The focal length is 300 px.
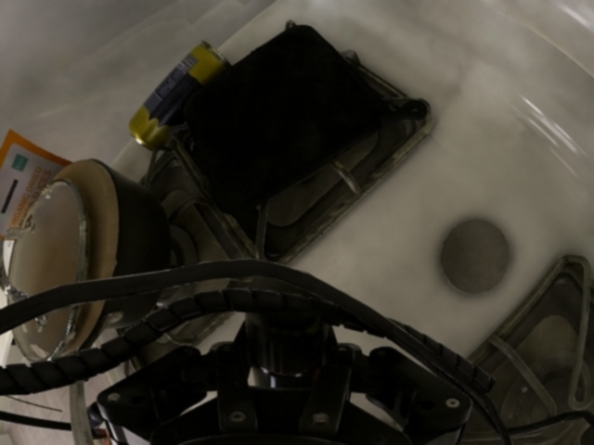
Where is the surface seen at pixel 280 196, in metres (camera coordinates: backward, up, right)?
(-0.316, 0.028, -0.017)

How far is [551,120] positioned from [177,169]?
0.416m

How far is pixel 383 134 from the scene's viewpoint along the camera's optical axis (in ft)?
0.949

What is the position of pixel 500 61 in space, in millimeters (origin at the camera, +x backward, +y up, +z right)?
(-203, 144, 183)

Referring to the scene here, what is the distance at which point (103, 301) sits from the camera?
0.182 meters

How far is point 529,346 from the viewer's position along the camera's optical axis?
0.662 ft

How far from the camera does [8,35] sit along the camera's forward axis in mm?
193

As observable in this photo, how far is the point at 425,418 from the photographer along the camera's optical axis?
0.080m

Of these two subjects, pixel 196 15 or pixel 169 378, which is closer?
pixel 169 378

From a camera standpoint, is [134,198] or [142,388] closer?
[142,388]

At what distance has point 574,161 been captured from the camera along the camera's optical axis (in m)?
0.189

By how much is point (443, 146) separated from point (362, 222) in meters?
0.105

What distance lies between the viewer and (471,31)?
0.206 meters

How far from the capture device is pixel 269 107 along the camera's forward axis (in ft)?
0.896

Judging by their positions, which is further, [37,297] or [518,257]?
[518,257]

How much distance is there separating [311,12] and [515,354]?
1.438ft

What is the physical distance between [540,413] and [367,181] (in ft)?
0.891
